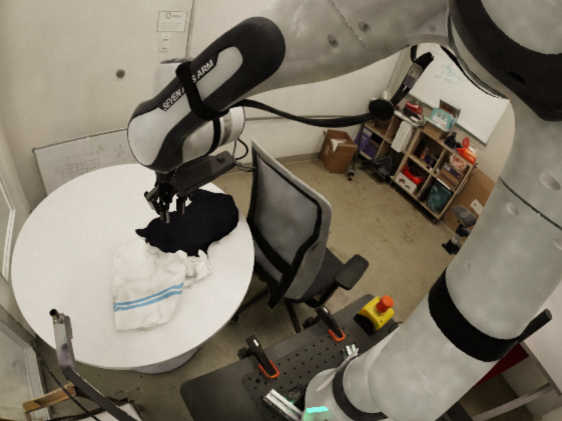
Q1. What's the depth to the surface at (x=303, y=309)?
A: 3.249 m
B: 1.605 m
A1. B

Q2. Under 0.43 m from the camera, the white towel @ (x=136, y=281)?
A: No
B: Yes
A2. A

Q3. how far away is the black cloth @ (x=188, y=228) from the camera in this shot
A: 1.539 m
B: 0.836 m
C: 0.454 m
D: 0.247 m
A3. B

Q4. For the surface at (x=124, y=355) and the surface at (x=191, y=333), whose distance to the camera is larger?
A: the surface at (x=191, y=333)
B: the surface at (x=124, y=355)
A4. A

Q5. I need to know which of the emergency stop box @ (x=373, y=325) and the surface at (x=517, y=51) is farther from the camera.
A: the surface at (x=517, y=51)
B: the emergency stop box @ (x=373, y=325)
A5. B

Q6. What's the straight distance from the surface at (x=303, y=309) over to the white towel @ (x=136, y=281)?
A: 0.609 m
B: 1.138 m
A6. B

